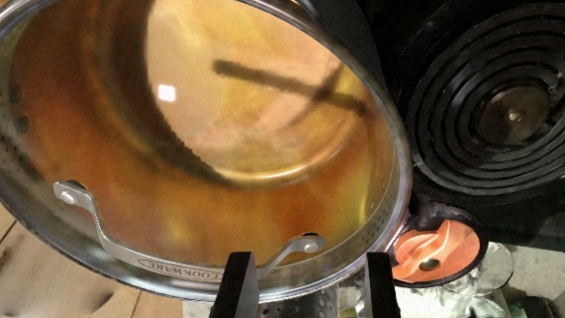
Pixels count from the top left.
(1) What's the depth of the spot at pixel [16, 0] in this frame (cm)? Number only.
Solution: 17
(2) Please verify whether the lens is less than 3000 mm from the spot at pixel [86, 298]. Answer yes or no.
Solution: yes
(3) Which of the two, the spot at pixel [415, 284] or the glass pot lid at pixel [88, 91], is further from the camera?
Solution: spot at pixel [415, 284]
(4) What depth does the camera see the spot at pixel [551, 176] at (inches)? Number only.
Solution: 14
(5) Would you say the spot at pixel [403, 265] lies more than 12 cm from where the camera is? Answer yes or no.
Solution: yes
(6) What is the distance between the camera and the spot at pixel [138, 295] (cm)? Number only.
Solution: 113
